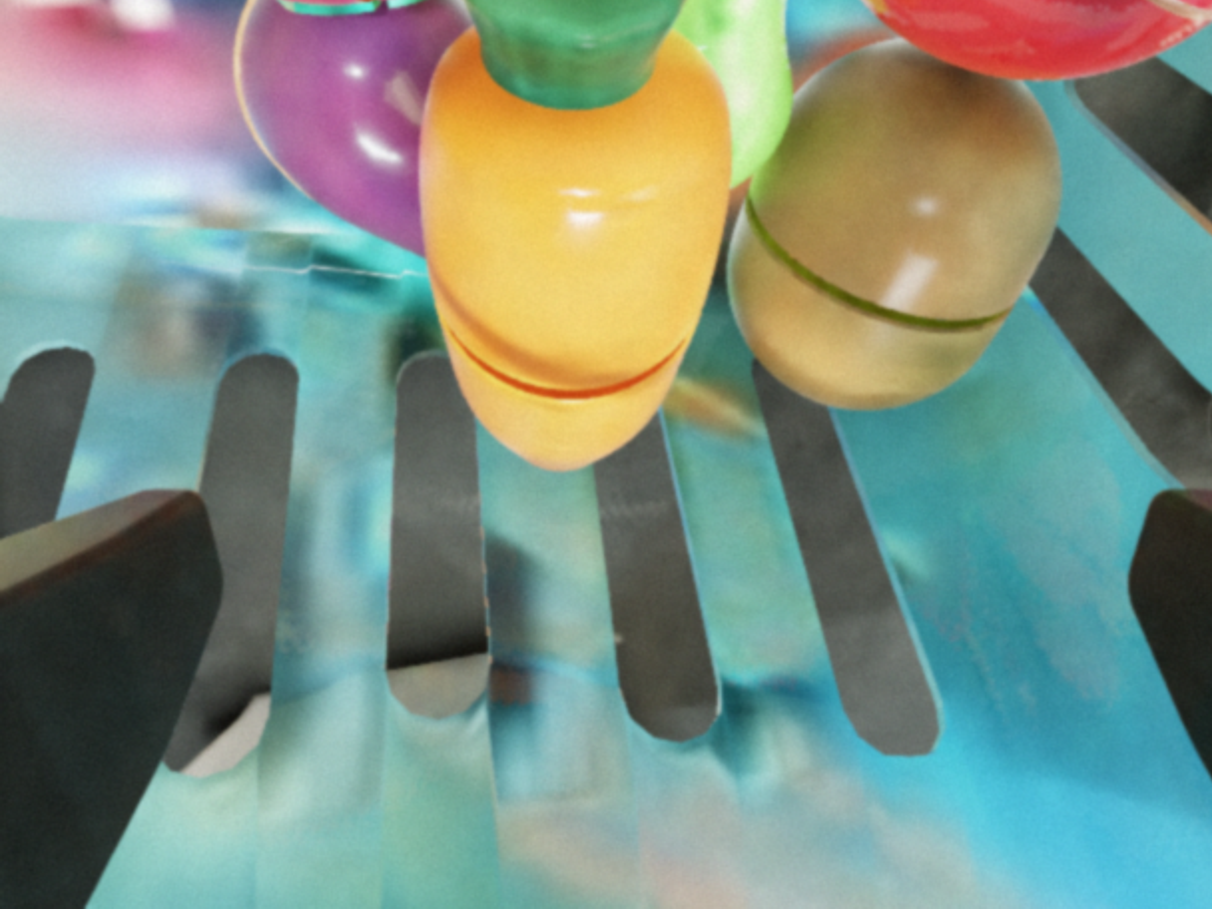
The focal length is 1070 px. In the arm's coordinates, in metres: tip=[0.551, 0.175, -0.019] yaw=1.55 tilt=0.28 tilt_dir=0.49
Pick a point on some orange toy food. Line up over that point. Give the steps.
Orange toy food: at (583, 54)
Going straight down, the gripper lands at: (622, 267)
Error right in the image ≈ -0.003 m
Error up in the image ≈ 0.022 m
Image right, in the arm's axes = (cos(yaw), sin(yaw)) = (cos(1.55), sin(1.55)) = (0.021, 1.000)
Image up, in the arm's axes = (-sin(yaw), cos(yaw)) = (-1.000, 0.021)
Move = error right · image right + error up · image up = -0.003 · (0.021, 1.000) + 0.022 · (-1.000, 0.021) = (-0.022, -0.003) m
Target = tip + move = (0.551, 0.175) + (-0.022, -0.003) = (0.529, 0.172) m
Length of the move = √((-0.022)² + (-0.003)²) = 0.022 m
Lined up before moving (within 0.02 m)? 0.022 ≥ 0.02, so no
